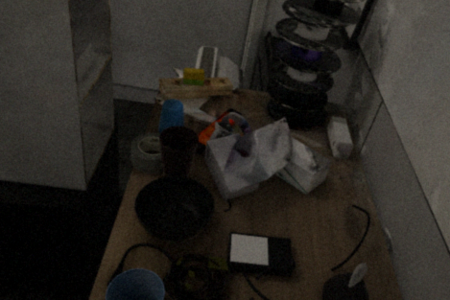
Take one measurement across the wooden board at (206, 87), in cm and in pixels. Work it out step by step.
Actual size ≈ 23.2 cm
Endpoints: (159, 88), (233, 87)
Size in the image = sqrt((233 - 159)^2 + (88 - 87)^2) = 74 px
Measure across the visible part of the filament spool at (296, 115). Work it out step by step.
Actual size ≈ 19.6 cm
Endpoints: (266, 110), (325, 121)
Size in the image = sqrt((325 - 266)^2 + (121 - 110)^2) = 60 px
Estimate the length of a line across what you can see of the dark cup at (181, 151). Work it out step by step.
Actual size ≈ 7.7 cm
Endpoints: (161, 151), (195, 151)
Size in the image = 195 - 161 = 34 px
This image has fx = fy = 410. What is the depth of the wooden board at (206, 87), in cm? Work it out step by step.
Distance from the camera = focal length * actual size / size in the image = 410 * 23.2 / 74 = 128.5 cm
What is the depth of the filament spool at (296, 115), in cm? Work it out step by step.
Distance from the camera = focal length * actual size / size in the image = 410 * 19.6 / 60 = 133.9 cm
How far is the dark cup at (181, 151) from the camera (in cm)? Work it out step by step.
Distance from the camera = focal length * actual size / size in the image = 410 * 7.7 / 34 = 92.9 cm
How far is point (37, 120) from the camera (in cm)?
107.7
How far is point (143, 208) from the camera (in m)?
0.910
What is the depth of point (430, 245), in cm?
81.1
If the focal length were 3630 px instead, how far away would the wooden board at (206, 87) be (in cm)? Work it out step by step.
Distance from the camera = focal length * actual size / size in the image = 3630 * 23.2 / 74 = 1138.1 cm
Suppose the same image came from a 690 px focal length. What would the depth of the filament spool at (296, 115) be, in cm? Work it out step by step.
Distance from the camera = focal length * actual size / size in the image = 690 * 19.6 / 60 = 225.4 cm
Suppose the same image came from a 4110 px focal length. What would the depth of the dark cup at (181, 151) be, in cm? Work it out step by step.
Distance from the camera = focal length * actual size / size in the image = 4110 * 7.7 / 34 = 930.8 cm
